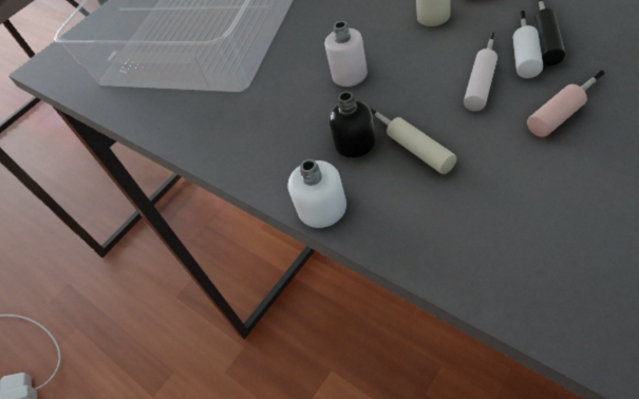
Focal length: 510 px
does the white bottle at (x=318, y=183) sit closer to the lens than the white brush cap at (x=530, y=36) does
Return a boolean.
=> true
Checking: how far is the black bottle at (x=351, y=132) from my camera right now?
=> 363 mm
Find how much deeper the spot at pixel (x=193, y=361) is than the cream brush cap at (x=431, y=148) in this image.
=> 756 mm
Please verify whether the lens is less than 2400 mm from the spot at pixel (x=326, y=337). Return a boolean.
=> true
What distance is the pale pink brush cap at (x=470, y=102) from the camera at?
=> 384 mm
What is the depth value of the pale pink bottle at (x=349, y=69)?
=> 419 mm
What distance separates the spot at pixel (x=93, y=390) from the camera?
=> 1117 mm
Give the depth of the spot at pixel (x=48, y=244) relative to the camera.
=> 1407 mm
